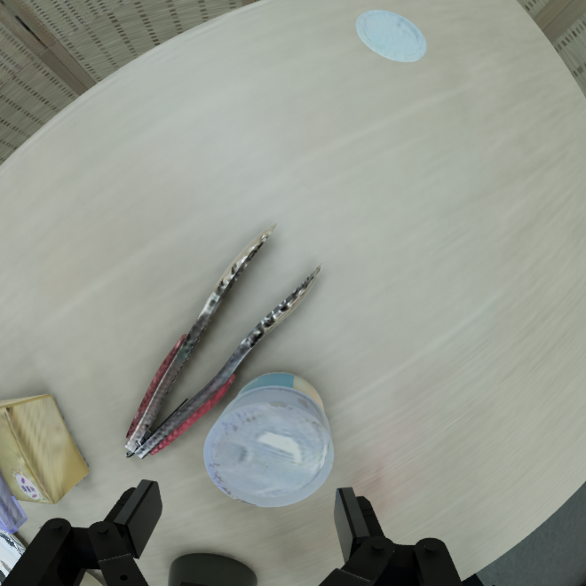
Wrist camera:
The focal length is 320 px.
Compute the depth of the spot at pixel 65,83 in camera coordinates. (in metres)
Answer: Roughly 0.554 m.
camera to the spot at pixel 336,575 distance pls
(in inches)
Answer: Around 2.7 in.
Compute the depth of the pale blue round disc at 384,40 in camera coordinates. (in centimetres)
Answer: 22.9 cm or so.
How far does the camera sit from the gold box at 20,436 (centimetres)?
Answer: I'd say 16.6 cm.
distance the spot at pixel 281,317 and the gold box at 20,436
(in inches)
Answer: 9.1 in
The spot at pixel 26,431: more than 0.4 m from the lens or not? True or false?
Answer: False.
